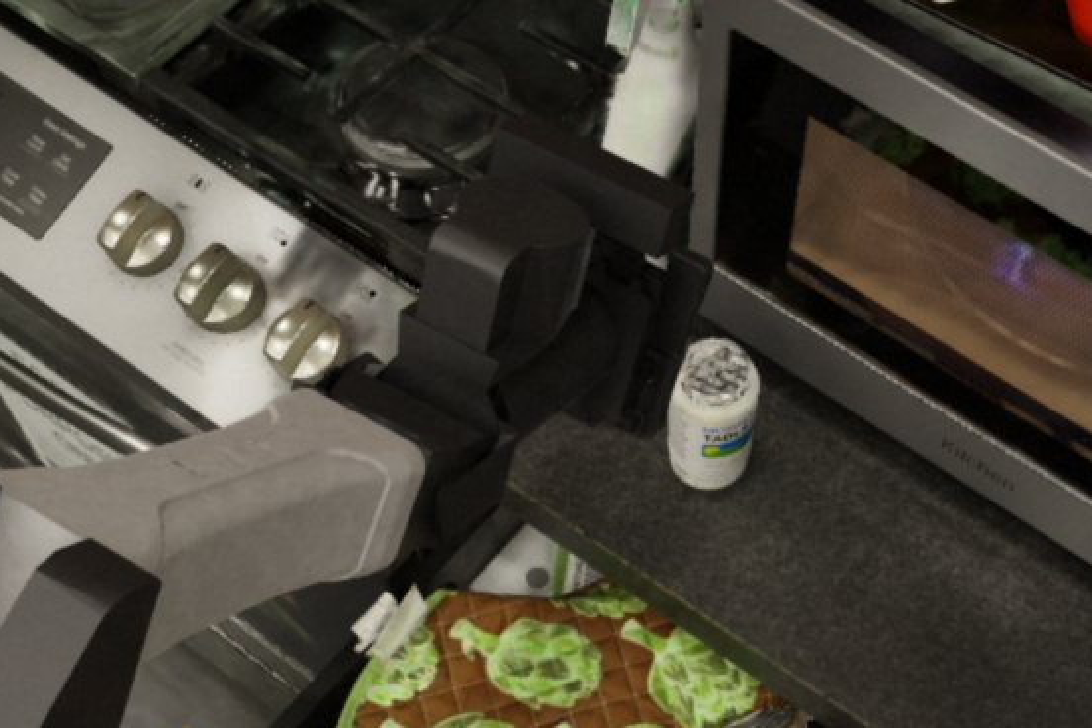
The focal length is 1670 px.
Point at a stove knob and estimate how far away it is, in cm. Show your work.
Pixel: (236, 291)
Opposite edges: (191, 263), (253, 324)
Apparent size = sqrt((253 - 191)^2 + (324 - 263)^2) = 87 px
Physical size: about 5.2 cm
Distance from the camera = focal length * physical size / apparent size = 1670 * 5.2 / 87 = 99.8 cm
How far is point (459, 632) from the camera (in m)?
1.075
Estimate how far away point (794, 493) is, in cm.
104.3
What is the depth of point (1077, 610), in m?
1.007
